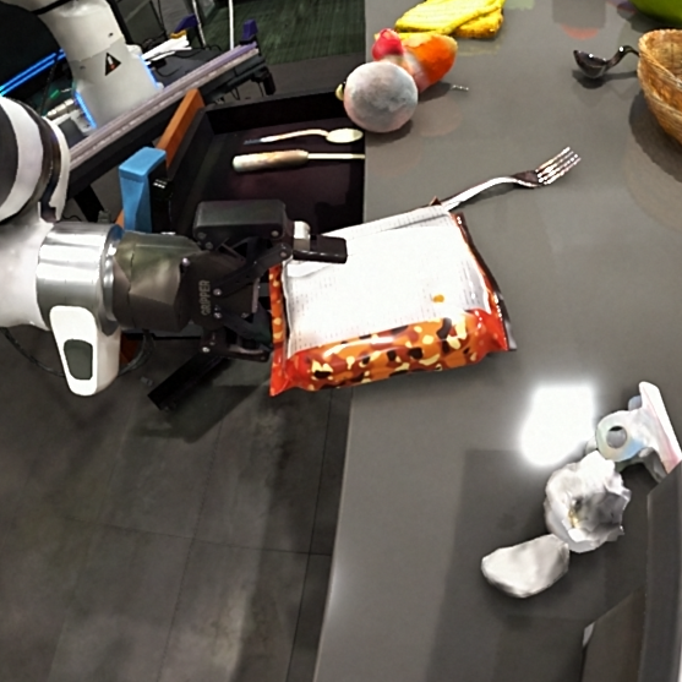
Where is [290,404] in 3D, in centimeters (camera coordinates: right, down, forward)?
(-13.6, 17.6, 143.9)

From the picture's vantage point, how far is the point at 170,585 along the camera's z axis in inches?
45.47

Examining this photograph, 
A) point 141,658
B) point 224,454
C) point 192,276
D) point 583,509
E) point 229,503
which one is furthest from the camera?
point 224,454

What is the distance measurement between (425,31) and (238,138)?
1.183ft

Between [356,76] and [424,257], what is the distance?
0.273 metres

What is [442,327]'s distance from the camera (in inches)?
13.23

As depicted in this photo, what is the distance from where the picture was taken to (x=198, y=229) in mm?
319

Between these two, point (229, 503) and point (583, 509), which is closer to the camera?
point (583, 509)

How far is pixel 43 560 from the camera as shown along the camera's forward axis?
1.211 m

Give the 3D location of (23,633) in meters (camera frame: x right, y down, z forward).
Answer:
(-0.804, 0.814, 1.075)

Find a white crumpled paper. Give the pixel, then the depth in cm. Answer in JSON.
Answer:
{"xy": [590, 485], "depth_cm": 25.2}

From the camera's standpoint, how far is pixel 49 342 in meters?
1.724

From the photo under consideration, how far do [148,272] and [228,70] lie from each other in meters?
0.731

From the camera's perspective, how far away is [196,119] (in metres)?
0.801

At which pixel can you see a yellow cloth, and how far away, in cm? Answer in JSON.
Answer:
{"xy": [454, 7], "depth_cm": 73.0}

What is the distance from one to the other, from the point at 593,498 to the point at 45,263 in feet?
1.209

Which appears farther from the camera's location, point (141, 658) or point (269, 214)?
point (141, 658)

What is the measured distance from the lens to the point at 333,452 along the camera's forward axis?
1.335 metres

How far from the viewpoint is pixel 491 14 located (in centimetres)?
68.5
